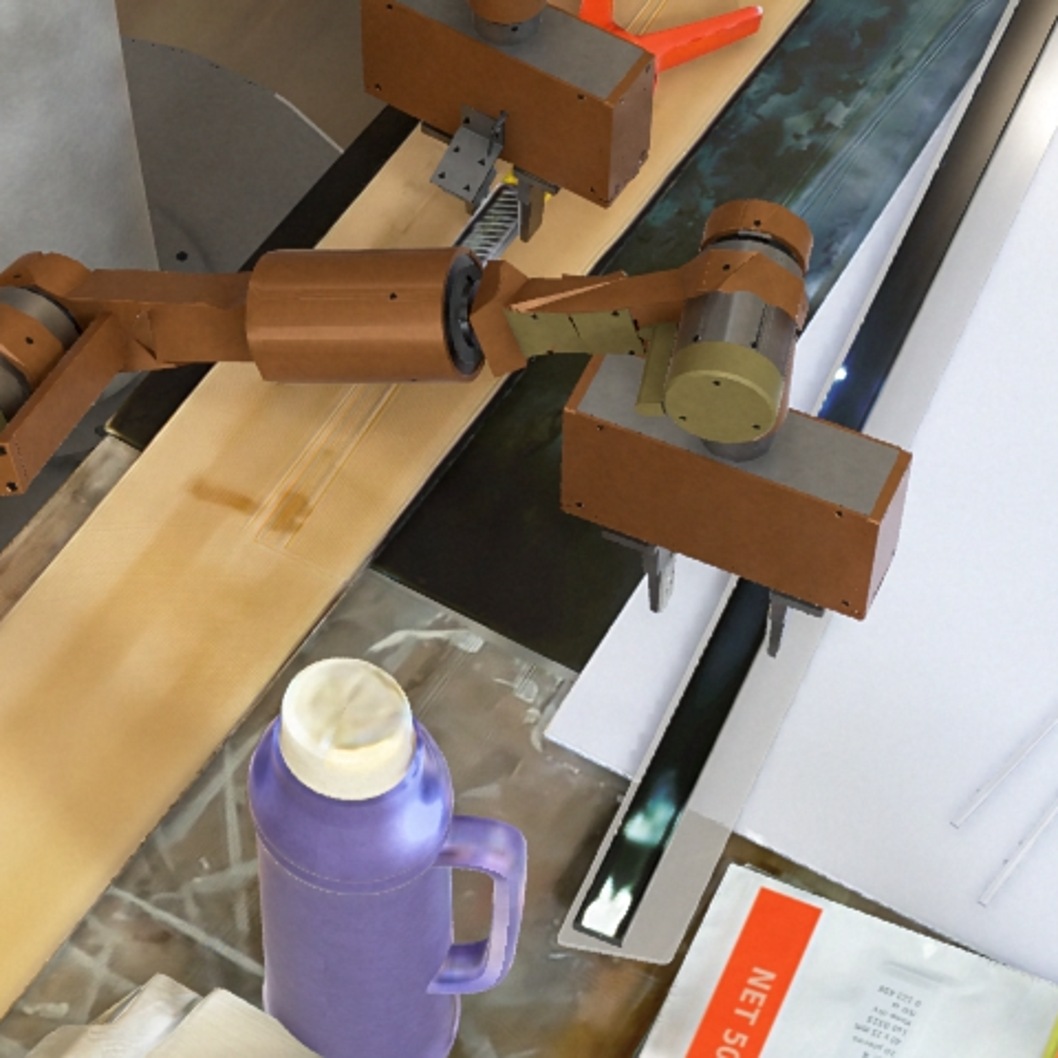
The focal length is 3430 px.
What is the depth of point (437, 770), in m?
1.48
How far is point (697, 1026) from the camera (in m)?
1.66
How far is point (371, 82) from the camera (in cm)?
185.5
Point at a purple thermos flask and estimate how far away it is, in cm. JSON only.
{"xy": [384, 854], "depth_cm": 145.9}
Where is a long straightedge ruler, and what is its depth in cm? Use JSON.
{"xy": [893, 375], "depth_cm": 189.9}
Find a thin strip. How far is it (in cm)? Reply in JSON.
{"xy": [997, 776], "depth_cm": 175.5}
